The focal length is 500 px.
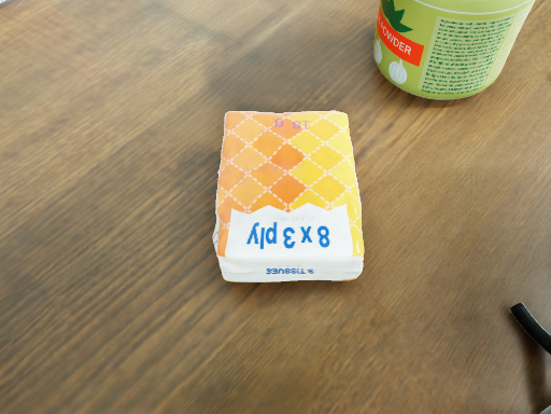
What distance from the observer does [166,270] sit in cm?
20.2

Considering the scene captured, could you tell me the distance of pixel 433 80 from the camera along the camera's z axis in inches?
9.18

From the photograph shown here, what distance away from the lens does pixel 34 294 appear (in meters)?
0.197

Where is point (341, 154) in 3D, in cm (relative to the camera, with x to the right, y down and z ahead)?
(2.6, -2.1, 19.8)

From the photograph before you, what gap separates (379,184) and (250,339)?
88 mm

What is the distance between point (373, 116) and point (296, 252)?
0.330ft

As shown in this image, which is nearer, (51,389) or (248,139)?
(51,389)

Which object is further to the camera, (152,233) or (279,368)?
(152,233)

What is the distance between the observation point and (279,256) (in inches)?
6.83

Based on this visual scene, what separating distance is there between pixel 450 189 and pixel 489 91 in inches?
2.64

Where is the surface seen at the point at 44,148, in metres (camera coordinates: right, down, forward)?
(-0.111, -0.028, 0.239)

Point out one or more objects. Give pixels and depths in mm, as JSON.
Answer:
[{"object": "orange tissue pack", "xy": [266, 174], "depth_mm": 193}]

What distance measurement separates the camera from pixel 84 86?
0.859 ft

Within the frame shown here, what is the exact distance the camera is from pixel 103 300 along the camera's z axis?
7.69 inches

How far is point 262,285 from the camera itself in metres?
0.197

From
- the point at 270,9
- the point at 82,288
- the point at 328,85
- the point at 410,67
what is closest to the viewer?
the point at 82,288

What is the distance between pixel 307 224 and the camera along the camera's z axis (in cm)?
18.0

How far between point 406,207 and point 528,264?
0.172 feet
